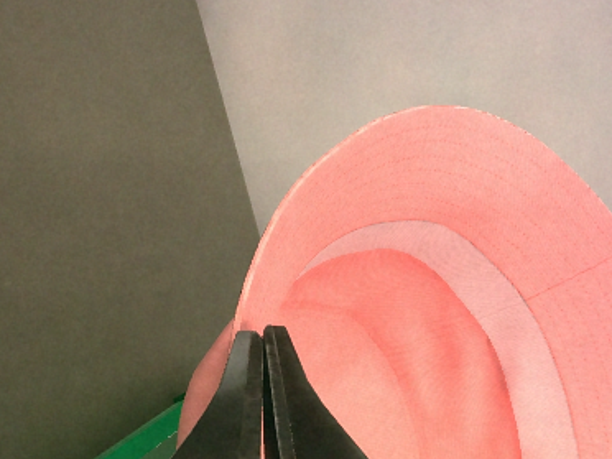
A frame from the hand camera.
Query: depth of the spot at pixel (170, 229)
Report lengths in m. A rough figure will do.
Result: 0.55 metres.
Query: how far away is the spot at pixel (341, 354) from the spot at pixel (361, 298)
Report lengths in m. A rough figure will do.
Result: 0.03 metres.
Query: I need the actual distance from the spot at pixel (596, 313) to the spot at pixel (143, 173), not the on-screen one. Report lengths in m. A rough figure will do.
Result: 0.35 metres.
